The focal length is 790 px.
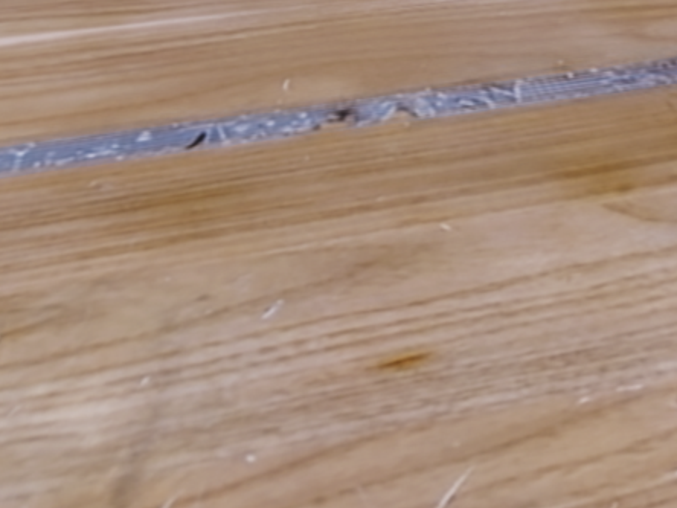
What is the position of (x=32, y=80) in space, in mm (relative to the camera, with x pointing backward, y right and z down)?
(-386, -128, -74)

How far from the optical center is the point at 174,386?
0.246 metres

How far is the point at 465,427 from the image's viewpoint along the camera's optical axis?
8.60 inches

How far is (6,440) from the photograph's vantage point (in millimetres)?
241

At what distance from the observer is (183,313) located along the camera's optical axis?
0.268m

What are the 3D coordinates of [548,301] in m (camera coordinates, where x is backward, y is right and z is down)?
(-0.249, 0.068, 0.015)

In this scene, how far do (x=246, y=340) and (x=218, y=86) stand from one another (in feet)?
0.495

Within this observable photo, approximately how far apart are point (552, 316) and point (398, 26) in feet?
0.651

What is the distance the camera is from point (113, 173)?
1.077 feet

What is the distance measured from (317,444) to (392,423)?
21mm

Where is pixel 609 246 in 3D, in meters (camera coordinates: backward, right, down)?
(-0.263, 0.093, -0.003)

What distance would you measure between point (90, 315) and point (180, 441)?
6.3 cm

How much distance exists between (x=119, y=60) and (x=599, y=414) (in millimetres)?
278

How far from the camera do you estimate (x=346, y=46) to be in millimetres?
382

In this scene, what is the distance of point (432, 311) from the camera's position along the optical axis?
253mm

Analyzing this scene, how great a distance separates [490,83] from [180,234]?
14.6 cm

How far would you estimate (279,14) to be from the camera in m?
0.411

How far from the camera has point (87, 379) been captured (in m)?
0.253
